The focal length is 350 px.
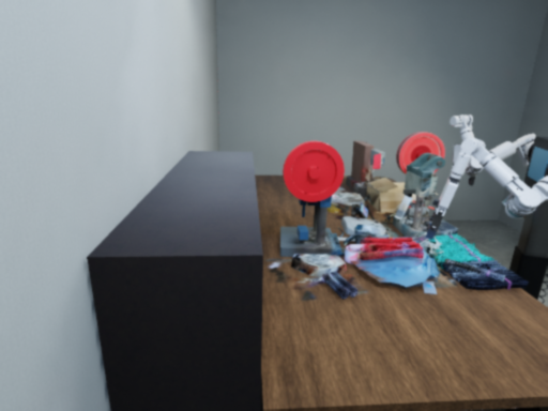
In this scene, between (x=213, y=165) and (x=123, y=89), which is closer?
(x=123, y=89)

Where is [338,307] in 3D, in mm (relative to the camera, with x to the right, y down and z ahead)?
(259, 410, 1403)

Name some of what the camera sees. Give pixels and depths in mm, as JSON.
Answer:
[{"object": "blue plastic bag", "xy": [405, 277], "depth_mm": 1554}, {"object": "bench machine", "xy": [415, 171], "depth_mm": 2049}]

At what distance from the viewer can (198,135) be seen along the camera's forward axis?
2.456 m

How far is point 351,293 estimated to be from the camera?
1.469m

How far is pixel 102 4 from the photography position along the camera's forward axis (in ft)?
2.677

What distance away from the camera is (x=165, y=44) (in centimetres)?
145.2

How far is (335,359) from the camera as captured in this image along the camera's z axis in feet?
3.712

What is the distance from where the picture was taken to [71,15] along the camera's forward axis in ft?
2.202

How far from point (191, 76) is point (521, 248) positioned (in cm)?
223.2

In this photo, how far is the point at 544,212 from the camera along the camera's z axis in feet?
6.399

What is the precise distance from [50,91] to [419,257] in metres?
1.595

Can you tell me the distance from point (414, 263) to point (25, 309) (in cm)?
154.0

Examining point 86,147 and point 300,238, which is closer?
point 86,147

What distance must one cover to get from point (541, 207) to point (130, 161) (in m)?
2.123

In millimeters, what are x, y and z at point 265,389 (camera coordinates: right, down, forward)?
(-23, 530, 1011)

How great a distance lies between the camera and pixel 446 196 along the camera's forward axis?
5.215ft

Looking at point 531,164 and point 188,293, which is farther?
point 531,164
